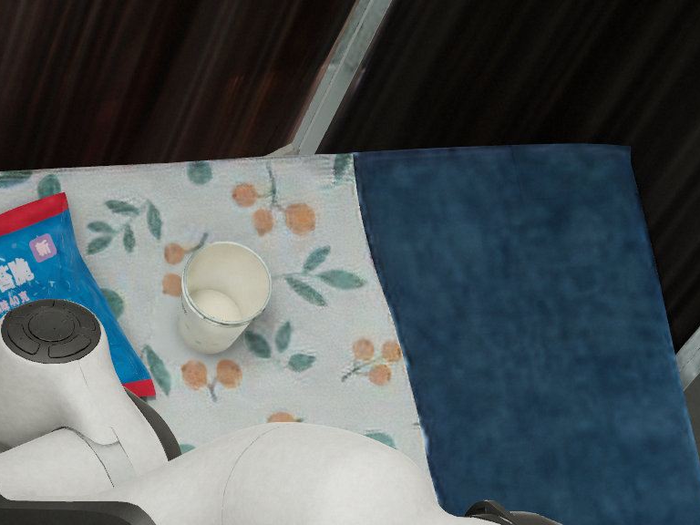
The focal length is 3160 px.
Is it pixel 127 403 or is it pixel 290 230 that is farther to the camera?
pixel 290 230

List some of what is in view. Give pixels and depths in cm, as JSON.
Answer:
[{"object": "paper cup", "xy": [237, 283], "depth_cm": 257.6}]

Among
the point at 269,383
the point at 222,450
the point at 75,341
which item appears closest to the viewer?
the point at 222,450

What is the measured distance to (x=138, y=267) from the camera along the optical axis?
8.539ft

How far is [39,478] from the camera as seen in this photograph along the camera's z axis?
2122mm

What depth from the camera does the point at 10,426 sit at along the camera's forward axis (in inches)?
86.25

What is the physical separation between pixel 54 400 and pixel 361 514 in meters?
0.366

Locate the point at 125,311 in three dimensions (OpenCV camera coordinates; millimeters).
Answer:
(-184, 40, 2585)

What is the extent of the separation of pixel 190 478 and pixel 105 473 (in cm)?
18.2

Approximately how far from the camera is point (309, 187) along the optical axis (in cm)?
266.7

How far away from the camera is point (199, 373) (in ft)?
8.454

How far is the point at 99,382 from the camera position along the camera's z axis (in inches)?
85.12

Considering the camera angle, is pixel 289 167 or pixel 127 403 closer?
pixel 127 403

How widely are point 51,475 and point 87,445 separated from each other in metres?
0.037

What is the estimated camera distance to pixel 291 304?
2.620 m

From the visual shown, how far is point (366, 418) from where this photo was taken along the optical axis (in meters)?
2.593

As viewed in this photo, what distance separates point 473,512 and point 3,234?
29.39 inches

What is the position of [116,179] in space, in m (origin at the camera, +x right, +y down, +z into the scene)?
(-0.195, -0.069, 2.629)
